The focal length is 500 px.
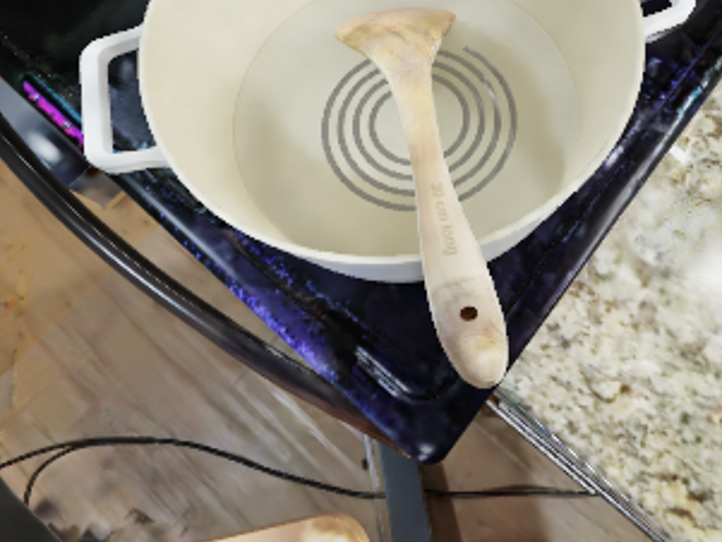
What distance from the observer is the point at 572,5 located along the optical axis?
0.268 meters

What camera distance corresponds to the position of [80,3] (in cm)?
42.6

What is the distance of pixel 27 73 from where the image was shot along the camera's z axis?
411 millimetres

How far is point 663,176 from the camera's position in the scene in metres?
0.360

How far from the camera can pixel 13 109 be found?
1.391 m

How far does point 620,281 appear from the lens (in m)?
0.352

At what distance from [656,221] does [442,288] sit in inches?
11.02

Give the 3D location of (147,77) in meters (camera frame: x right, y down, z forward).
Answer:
(-0.096, -0.096, 0.248)

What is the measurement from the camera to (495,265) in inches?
12.43

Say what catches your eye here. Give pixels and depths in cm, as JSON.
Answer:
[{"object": "oven door", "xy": [305, 387], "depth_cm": 39.1}, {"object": "wooden spoon", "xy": [459, 293], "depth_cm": 16.2}]

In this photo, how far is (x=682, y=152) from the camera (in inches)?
14.20

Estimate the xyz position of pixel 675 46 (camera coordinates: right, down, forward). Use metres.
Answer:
(0.239, -0.171, 0.321)

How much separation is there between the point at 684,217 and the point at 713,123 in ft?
0.298
